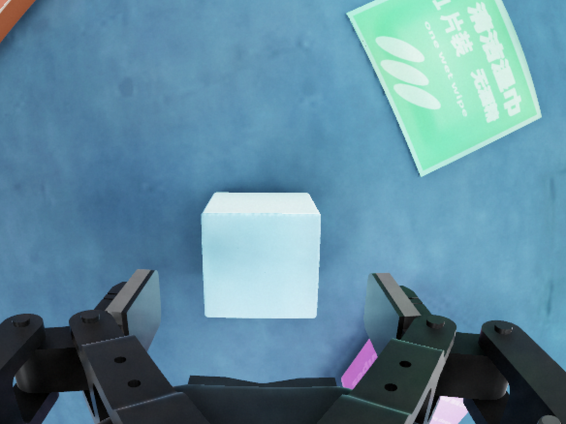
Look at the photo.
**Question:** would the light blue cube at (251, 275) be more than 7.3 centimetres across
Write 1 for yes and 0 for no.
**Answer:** 0

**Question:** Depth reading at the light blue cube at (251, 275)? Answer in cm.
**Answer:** It's roughly 18 centimetres from the lens.

